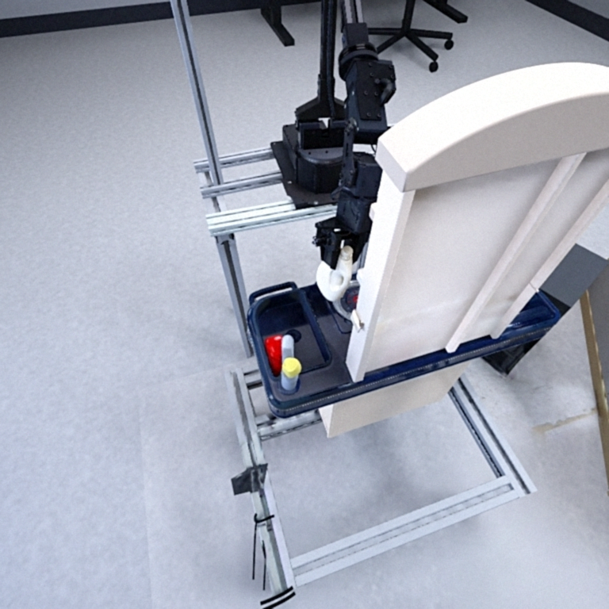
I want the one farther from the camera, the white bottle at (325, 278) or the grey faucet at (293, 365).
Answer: the white bottle
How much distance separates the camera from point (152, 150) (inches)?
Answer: 69.7 inches
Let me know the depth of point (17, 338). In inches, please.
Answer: 46.0 inches
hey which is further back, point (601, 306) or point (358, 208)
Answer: point (601, 306)
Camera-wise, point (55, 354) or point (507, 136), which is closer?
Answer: point (507, 136)
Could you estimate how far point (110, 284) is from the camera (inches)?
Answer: 50.9 inches
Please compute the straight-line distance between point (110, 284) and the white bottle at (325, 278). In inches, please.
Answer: 40.8 inches
